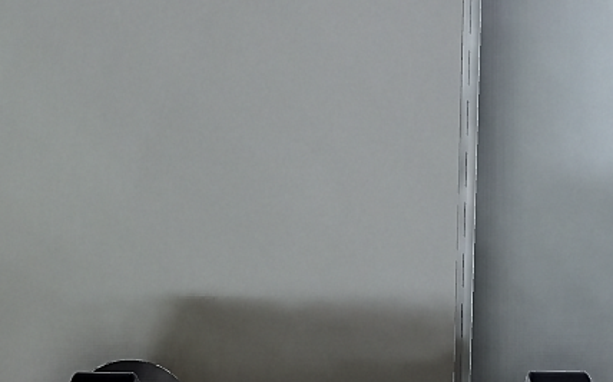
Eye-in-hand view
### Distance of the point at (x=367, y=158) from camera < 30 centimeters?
yes

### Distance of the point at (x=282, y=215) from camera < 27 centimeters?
yes

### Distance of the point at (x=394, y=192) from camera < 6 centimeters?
no

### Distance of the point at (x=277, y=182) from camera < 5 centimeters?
no

